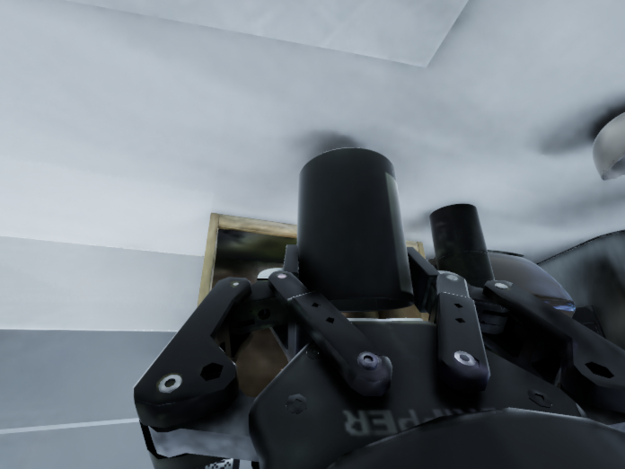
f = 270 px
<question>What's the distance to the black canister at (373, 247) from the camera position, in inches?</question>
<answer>5.1 inches.</answer>
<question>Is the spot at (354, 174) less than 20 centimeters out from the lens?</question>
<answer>Yes.</answer>
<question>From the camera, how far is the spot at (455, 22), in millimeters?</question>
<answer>112 millimeters.</answer>
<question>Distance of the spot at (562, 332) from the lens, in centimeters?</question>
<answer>8.9 centimeters.</answer>
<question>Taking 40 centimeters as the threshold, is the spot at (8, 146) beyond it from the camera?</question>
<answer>No.</answer>
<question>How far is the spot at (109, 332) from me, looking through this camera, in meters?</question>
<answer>0.339 meters.</answer>
